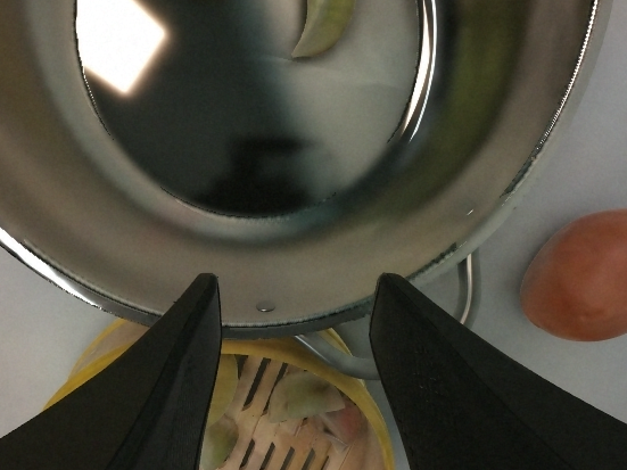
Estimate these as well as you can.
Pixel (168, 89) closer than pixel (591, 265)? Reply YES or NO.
YES
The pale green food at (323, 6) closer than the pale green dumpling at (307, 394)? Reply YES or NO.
YES
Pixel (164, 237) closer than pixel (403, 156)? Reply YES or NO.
YES
